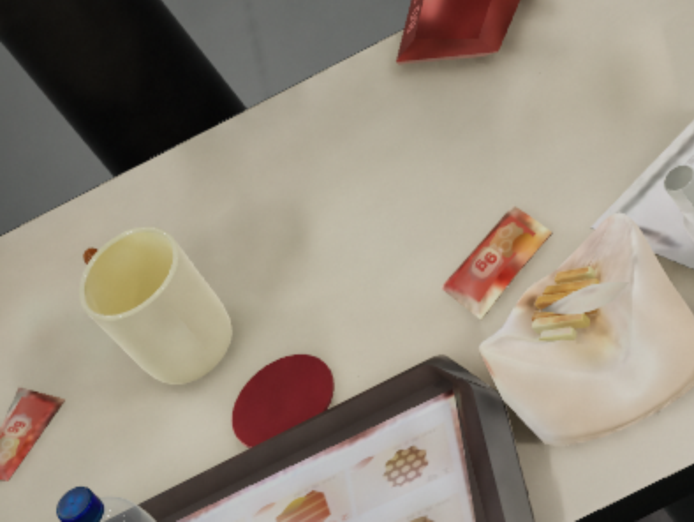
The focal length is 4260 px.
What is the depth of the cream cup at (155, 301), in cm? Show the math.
Actual span ≈ 13.0 cm
Opposite edges: (101, 247), (217, 363)
Span in the image = √((217 - 101)² + (363 - 247)²) = 164 px
Distance = focal length × actual span / span in the image = 4260 × 13.0 / 164 = 337.7 cm
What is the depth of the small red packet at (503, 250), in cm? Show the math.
Actual span ≈ 8.9 cm
Opposite edges: (461, 303), (531, 217)
Span in the image = √((531 - 461)² + (303 - 217)²) = 111 px
Distance = focal length × actual span / span in the image = 4260 × 8.9 / 111 = 341.6 cm
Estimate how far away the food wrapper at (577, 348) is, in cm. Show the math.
Actual span ≈ 15.2 cm
Opposite edges: (502, 397), (674, 288)
Span in the image = √((674 - 502)² + (397 - 288)²) = 204 px
Distance = focal length × actual span / span in the image = 4260 × 15.2 / 204 = 317.4 cm
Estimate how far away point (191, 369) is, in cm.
338.5
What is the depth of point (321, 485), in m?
3.256
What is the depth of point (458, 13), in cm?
349.0
